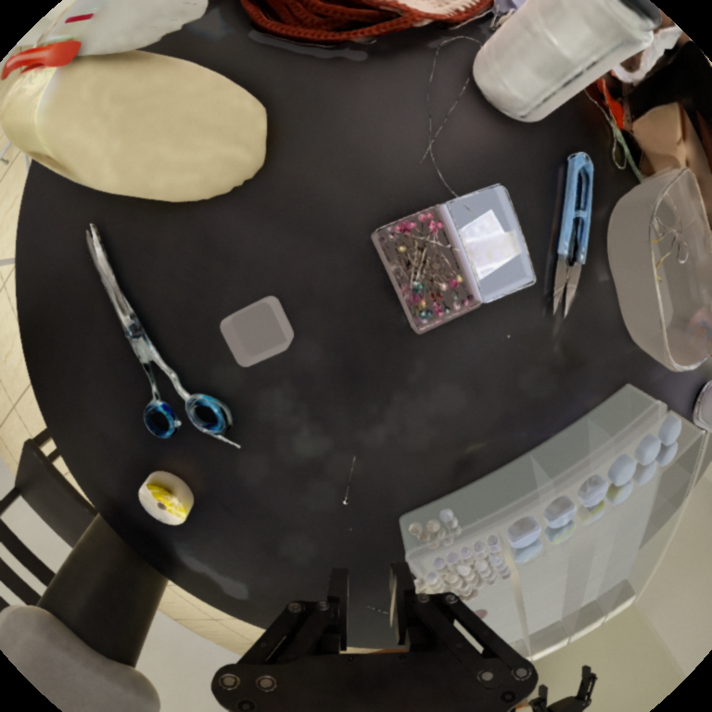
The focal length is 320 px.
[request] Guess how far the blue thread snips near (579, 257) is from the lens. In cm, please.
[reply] 14.9 cm
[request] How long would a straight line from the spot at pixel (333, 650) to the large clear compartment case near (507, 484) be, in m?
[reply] 0.157 m
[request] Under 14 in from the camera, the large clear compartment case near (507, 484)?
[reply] yes
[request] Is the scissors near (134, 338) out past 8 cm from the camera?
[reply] yes
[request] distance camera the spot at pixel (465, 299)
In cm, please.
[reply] 15.6 cm
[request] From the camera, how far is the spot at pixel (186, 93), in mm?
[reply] 92 mm
